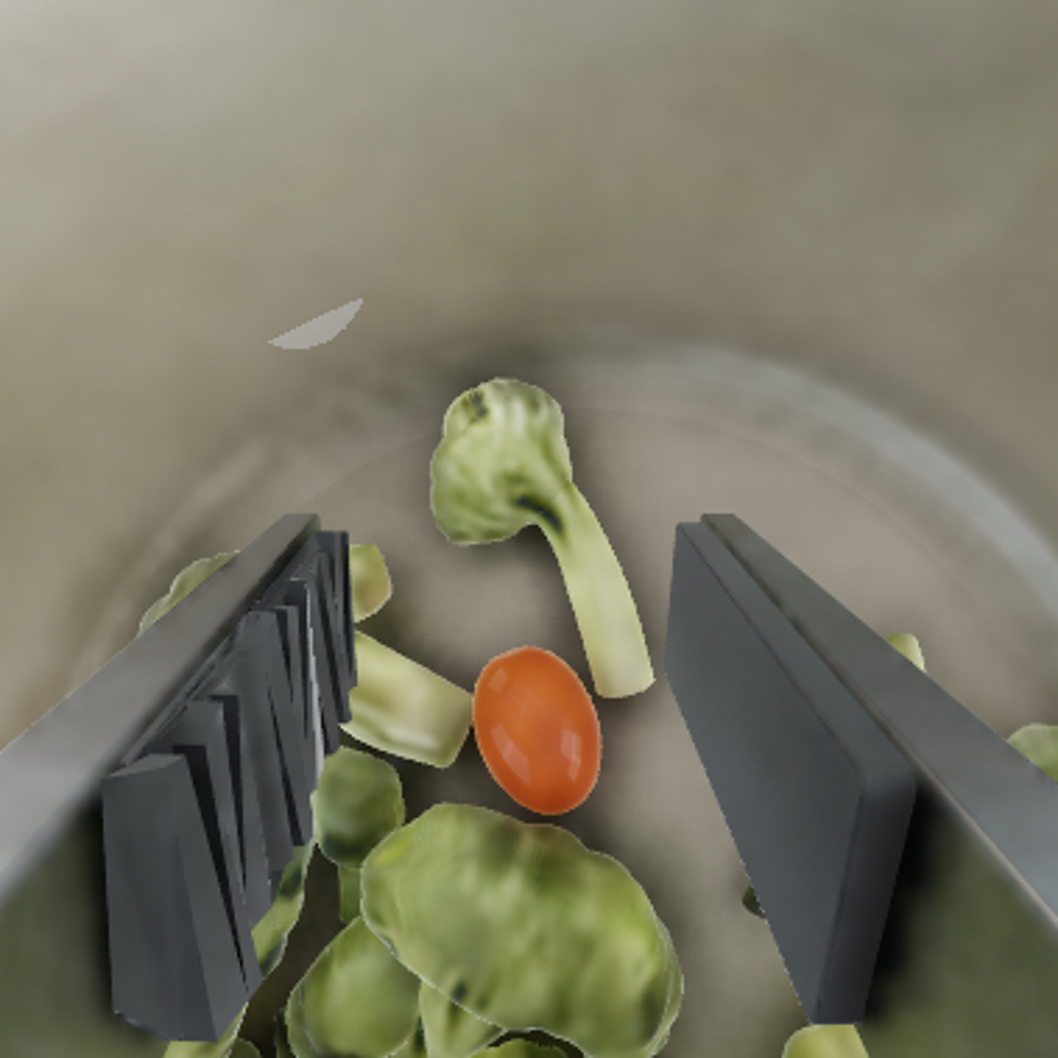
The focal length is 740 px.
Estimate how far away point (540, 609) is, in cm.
15.6
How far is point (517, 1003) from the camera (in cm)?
11.6
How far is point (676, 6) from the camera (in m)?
0.078
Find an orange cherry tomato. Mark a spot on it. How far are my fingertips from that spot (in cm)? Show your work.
Where the fingertips would meet: pixel (512, 600), depth ≈ 8.5 cm
Orange cherry tomato: pixel (529, 699), depth ≈ 13.0 cm
Forward = object depth - fingertip depth = 13.0 - 8.5 = 4.5 cm
Right of the fingertips ≈ 0.1 cm
Down from the fingertips ≈ 1.8 cm
Total distance = √(forward² + right² + down²) = √(4.5² + 0.1² + 1.8²) = 4.8 cm
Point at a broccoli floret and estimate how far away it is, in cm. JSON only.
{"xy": [478, 470], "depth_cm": 13.4}
